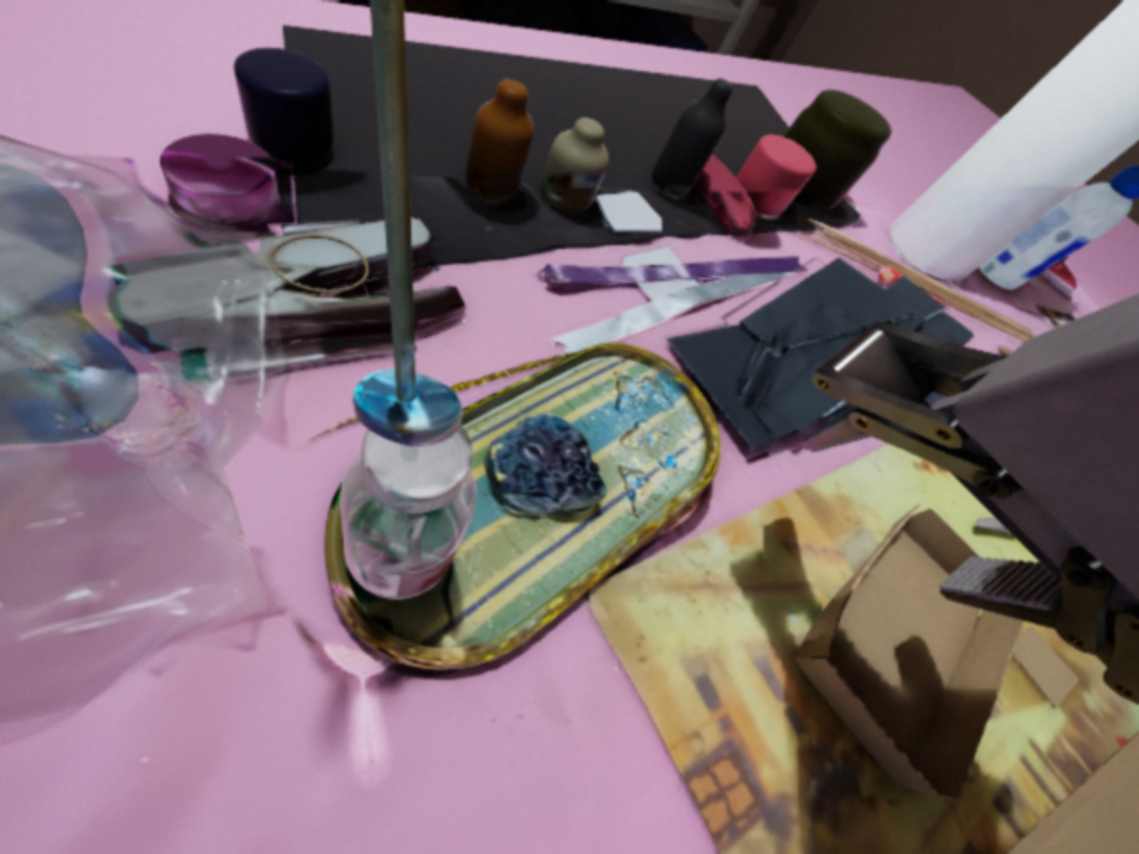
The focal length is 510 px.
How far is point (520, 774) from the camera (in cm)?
20.3
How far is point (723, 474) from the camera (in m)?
0.312
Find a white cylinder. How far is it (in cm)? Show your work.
Position in the image: (1017, 191)
Endpoints: (1021, 99), (1094, 176)
Size in the image = sqrt((1094 - 1021)^2 + (176 - 99)^2) = 106 px
Physical size ≈ 8.9 cm
Depth = focal length * physical size / size in the image = 510 * 8.9 / 106 = 42.8 cm
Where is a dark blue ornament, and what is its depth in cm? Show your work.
Position in the image: (534, 481)
Endpoints: (518, 421), (564, 513)
Size in the image = sqrt((564 - 518)^2 + (513 - 421)^2) = 103 px
Physical size ≈ 5.4 cm
Depth = focal length * physical size / size in the image = 510 * 5.4 / 103 = 26.7 cm
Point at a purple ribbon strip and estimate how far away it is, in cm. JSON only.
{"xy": [593, 276], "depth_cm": 37.0}
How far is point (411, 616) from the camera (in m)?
0.218
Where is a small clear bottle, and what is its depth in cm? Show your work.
Position in the image: (408, 513)
Endpoints: (341, 515), (473, 510)
Size in the image = sqrt((473 - 341)^2 + (515 - 510)^2) = 132 px
Physical size ≈ 4.3 cm
Depth = focal length * physical size / size in the image = 510 * 4.3 / 132 = 16.6 cm
